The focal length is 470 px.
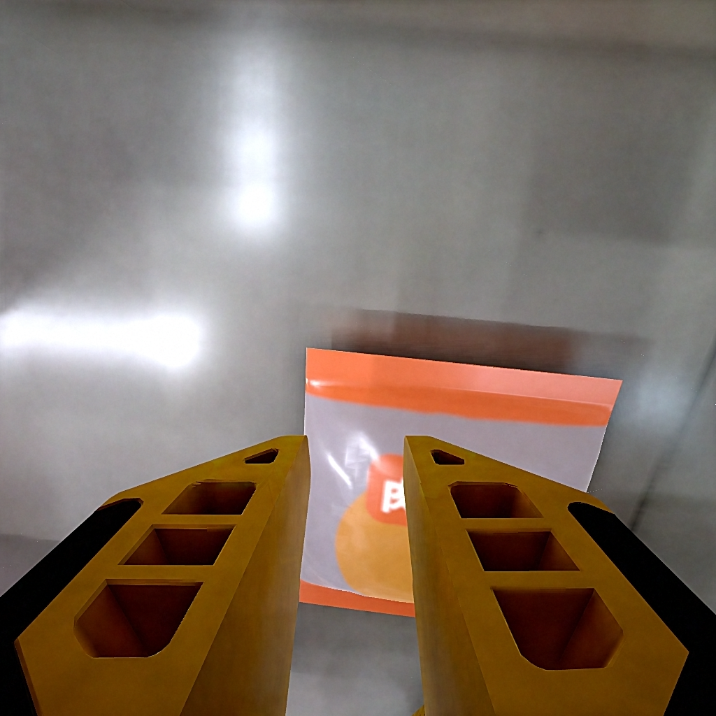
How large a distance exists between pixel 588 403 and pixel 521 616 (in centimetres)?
14.5

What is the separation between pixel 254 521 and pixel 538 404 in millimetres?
145

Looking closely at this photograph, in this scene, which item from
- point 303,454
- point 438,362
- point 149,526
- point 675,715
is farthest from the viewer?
point 438,362

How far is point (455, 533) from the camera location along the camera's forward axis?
6.0 cm

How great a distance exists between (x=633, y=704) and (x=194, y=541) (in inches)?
2.05

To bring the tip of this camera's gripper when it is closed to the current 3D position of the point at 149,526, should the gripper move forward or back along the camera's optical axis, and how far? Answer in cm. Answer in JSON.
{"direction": "back", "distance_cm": 3.6}

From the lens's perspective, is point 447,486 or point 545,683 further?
point 447,486

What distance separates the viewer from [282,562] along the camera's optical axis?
74mm

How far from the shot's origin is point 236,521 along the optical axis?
0.208 ft

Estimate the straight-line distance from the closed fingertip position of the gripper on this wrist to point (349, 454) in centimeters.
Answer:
8.5

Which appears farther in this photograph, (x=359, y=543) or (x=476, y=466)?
(x=359, y=543)

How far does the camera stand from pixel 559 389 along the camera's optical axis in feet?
0.58

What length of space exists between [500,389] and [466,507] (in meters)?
0.11

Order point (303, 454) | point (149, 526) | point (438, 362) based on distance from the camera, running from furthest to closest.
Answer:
point (438, 362)
point (303, 454)
point (149, 526)

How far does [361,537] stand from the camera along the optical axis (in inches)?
7.56

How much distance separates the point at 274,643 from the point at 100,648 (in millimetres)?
27

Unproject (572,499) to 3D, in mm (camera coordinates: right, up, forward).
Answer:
(31, -21, 68)

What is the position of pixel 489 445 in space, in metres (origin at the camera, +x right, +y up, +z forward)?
(0.050, -0.033, 0.177)

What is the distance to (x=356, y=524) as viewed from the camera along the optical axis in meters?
0.19

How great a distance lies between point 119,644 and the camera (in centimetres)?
5.5

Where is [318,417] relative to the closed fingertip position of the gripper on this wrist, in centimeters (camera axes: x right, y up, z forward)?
(-1.5, -0.4, 8.7)

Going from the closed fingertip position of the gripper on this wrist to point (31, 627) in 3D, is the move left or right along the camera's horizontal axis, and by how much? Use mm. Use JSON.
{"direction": "left", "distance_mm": 31}

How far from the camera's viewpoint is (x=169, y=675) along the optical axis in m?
0.04

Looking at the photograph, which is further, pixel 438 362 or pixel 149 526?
pixel 438 362

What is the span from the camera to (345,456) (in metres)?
0.18

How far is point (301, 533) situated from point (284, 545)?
0.65 inches

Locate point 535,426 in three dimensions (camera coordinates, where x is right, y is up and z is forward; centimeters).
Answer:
(6.8, -2.6, 17.9)
